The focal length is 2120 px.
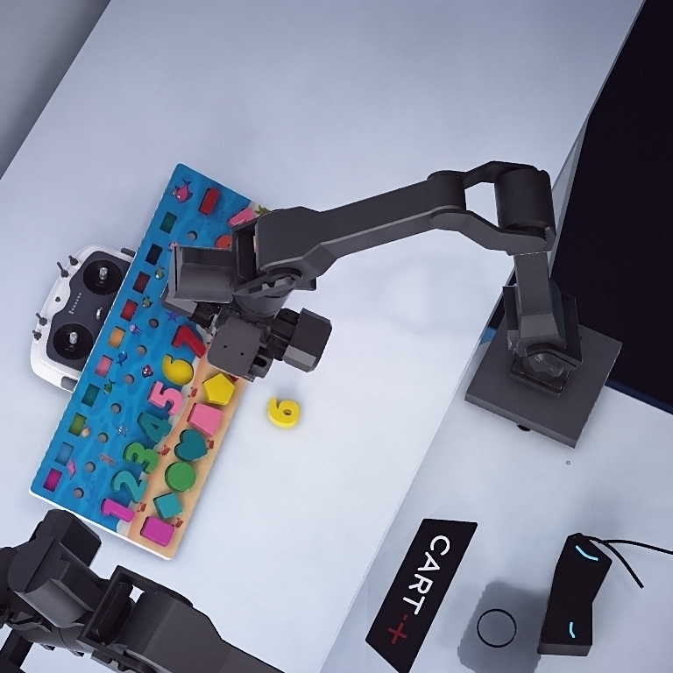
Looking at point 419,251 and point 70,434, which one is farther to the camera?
point 419,251

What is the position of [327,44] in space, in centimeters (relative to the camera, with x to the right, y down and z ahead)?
(-1.1, -36.5, 264.2)

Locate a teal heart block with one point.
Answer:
(197, 446)

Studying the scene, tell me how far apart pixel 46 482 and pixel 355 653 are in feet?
1.280

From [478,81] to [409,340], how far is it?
0.368 meters

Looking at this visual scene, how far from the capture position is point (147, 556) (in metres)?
2.343

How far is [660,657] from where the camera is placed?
2351 mm

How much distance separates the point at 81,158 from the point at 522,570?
727 mm

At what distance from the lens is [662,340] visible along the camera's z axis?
131.56 inches

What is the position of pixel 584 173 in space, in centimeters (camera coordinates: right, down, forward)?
(40.7, -26.8, 347.2)

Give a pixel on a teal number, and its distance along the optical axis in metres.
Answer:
[147, 426], 2.359 metres

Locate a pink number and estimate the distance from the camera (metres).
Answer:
[162, 399], 2.375 metres

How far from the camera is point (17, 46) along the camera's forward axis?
100.03 inches

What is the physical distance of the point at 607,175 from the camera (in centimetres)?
347.1

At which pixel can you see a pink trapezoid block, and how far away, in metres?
(198, 419), 2.384 metres

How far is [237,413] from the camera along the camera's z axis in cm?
242.0

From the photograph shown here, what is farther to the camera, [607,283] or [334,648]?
[607,283]

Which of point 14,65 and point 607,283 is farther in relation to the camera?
point 607,283

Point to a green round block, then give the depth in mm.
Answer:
(180, 476), 2356 mm

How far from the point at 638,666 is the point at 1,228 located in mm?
901

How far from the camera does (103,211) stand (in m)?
2.531

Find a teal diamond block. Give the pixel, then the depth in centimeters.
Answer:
(162, 505), 233.8 centimeters

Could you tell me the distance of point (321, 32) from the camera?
2649mm
